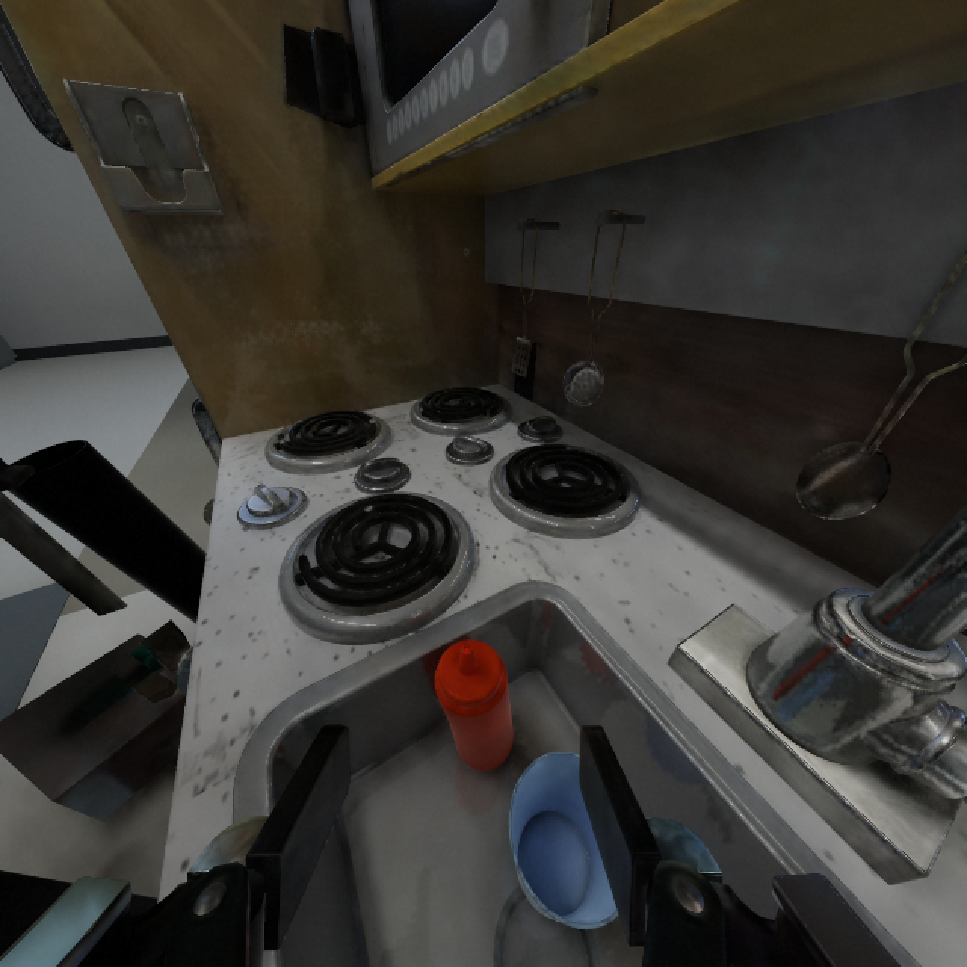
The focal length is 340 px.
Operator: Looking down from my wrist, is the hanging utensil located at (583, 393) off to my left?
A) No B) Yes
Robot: A) No
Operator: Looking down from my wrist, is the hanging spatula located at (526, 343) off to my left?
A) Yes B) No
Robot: B) No
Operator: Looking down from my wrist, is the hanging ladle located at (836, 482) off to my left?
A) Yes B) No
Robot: B) No
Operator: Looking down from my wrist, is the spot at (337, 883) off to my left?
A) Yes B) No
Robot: A) Yes
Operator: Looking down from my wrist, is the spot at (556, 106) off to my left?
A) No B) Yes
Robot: A) No
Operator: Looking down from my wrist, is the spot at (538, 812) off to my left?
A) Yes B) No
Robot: B) No
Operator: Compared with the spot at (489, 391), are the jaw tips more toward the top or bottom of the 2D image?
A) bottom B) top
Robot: A) bottom
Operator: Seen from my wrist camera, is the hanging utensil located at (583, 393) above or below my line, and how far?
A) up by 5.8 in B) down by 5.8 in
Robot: A) up by 5.8 in
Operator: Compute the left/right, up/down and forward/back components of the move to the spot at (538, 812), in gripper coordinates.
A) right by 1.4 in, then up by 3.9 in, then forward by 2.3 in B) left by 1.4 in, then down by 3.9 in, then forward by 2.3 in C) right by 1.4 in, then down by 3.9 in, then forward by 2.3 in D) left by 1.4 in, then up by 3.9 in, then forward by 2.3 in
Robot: C) right by 1.4 in, then down by 3.9 in, then forward by 2.3 in
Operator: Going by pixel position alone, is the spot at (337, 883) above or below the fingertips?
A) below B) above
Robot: A) below
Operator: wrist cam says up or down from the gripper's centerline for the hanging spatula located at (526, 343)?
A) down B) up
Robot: B) up
